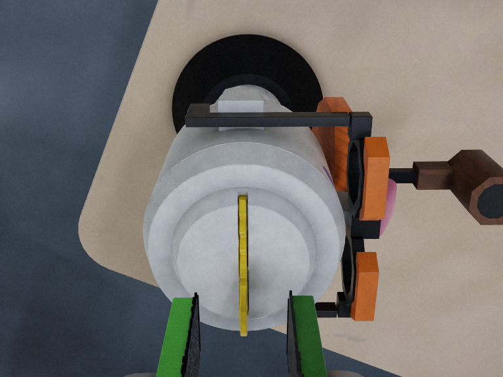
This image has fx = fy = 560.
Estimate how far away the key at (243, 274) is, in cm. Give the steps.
Physical size ≈ 5.0 cm
Endpoints: (242, 194), (244, 336)
Size in pixels = √((244 - 242)² + (336 - 194)²) = 142 px
Distance = focal length × physical size / size in pixels = 560 × 5.0 / 142 = 19.7 cm
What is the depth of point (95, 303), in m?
1.543
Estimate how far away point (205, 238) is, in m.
0.198
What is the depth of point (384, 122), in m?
0.389
